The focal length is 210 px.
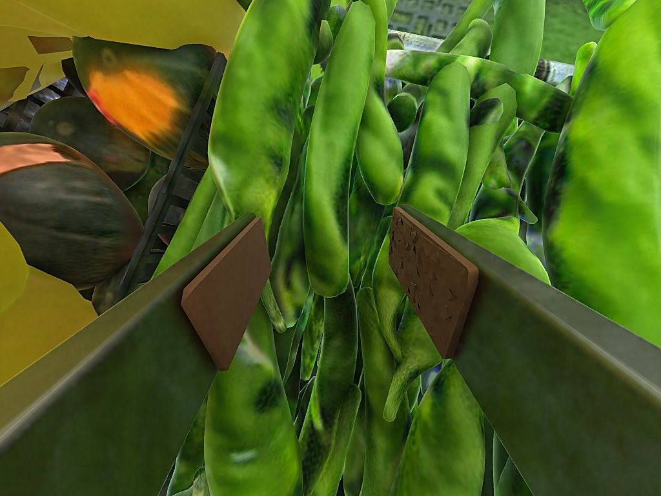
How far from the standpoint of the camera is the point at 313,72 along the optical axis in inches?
8.57

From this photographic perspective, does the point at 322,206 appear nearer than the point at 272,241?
Yes

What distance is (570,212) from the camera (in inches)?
3.51

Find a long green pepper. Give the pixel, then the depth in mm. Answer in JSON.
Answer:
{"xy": [337, 106], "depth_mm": 96}

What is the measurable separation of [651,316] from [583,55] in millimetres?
173

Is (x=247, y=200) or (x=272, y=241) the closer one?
(x=247, y=200)

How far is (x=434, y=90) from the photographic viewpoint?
0.395 ft

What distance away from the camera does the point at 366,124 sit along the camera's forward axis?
0.108 m

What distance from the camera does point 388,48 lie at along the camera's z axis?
0.542 feet

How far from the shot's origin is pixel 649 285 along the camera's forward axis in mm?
74

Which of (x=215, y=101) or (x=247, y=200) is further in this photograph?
(x=215, y=101)

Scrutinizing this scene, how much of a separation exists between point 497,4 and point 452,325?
20.4 centimetres

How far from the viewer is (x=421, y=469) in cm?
7.3

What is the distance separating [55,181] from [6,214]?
31mm

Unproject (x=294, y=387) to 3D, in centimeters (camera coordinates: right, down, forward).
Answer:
(-3.2, 12.4, 18.3)

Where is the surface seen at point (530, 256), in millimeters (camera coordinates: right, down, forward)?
(79, 3, 81)

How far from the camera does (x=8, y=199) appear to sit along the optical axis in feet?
0.421

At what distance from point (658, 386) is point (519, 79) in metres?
0.160
